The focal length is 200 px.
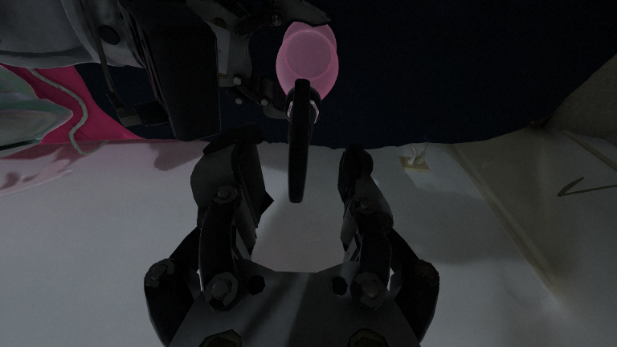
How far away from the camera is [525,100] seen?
0.311m

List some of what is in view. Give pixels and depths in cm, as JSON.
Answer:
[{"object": "wall socket", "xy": [411, 161], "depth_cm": 73.0}, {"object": "pale grey-green cord", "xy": [67, 91], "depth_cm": 29.9}, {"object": "thin hooked strip", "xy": [571, 184], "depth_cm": 34.1}]

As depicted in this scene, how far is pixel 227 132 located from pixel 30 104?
0.388m

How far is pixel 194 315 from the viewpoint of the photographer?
5.7cm

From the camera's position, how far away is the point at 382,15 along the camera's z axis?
0.232 m

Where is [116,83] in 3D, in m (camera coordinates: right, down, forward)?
(-0.280, -0.132, 0.293)

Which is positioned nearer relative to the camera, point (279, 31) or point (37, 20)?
point (37, 20)

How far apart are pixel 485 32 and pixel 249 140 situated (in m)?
0.327

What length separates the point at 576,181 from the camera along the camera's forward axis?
1.115 ft

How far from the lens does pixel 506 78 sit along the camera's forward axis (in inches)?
11.24

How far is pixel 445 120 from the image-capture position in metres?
0.338

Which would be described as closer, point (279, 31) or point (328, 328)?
point (328, 328)

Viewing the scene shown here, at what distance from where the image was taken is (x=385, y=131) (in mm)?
356

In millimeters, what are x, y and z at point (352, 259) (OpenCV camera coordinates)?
(17, 34, 80)

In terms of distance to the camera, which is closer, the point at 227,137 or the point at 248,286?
the point at 248,286

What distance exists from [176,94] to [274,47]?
7.71 inches

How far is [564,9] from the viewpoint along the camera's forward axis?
0.227 meters

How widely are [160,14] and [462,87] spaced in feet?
1.191
